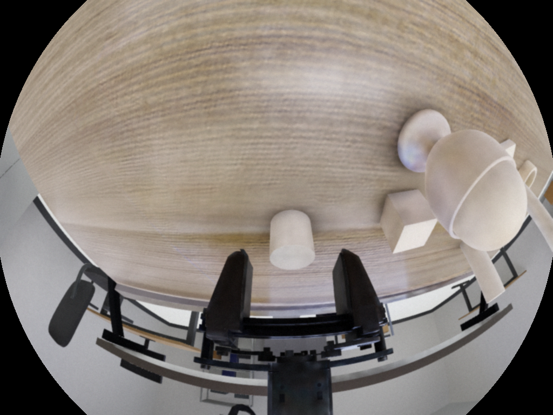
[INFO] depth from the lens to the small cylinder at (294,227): 5 inches.
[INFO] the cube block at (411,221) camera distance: 4 inches.
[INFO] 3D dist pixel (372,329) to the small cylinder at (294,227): 3 inches.
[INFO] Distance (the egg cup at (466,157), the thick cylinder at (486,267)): 8 inches.
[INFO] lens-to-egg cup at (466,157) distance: 2 inches.
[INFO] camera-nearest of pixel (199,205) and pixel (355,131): Pixel (355,131).
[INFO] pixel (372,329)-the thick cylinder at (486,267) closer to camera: Pixel (372,329).
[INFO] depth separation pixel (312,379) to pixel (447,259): 5 inches.
